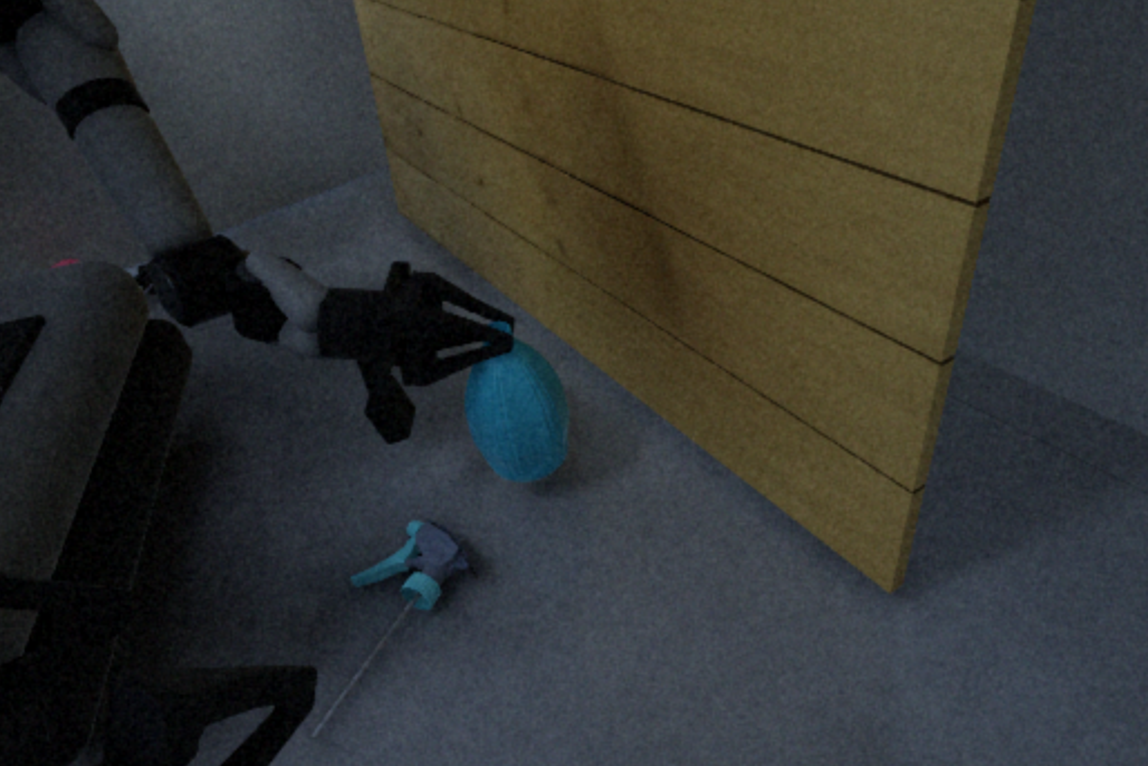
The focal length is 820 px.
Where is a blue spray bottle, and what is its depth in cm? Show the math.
Location: (512, 405)
Endpoints: (475, 443), (562, 386)
Apparent size = √((562 − 475)² + (443 − 386)²) = 104 px
Physical size ≈ 8.9 cm
Distance from the camera = focal length × physical size / apparent size = 820 × 8.9 / 104 = 70.2 cm
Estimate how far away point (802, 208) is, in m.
0.521
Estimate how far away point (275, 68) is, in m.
1.237
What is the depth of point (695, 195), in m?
0.608
